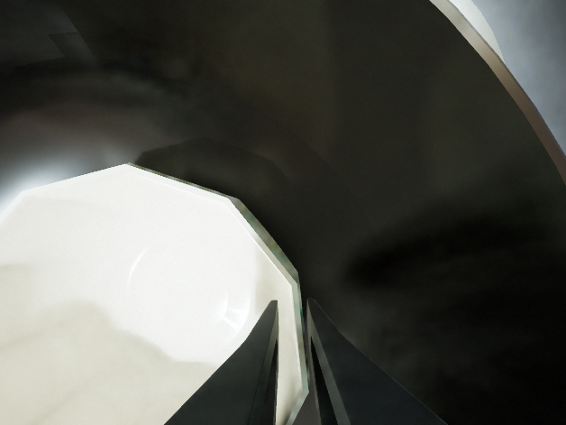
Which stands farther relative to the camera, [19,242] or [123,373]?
[123,373]

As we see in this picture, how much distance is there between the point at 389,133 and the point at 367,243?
0.169 ft

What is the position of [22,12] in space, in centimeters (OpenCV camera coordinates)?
(-9.4, -7.2, 8.6)

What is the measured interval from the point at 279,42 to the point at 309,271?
0.345ft

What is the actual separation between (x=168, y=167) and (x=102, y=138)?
0.111 ft

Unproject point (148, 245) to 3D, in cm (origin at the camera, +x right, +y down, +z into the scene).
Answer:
(-7.6, 1.9, 13.1)

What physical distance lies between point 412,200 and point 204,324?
12.4 cm

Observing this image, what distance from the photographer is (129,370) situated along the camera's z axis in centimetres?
12.6

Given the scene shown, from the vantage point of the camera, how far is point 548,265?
53 mm

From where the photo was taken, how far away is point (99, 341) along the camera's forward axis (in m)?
0.125

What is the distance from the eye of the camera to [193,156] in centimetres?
12.5

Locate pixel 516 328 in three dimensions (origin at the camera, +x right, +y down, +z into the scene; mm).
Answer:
(70, 35, 64)

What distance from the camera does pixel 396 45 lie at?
0.056 m

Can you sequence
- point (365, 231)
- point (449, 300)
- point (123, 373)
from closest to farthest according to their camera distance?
1. point (449, 300)
2. point (365, 231)
3. point (123, 373)

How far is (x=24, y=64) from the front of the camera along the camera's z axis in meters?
0.098

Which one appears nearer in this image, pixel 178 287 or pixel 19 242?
pixel 19 242

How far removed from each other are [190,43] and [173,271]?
0.110 metres

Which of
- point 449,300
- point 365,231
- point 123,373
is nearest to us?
point 449,300

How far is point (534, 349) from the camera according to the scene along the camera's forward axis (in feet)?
0.198

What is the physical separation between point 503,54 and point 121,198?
19.8 centimetres

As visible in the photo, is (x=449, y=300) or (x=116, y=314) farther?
(x=116, y=314)

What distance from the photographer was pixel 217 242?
0.129 m

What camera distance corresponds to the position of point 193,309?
0.425 ft
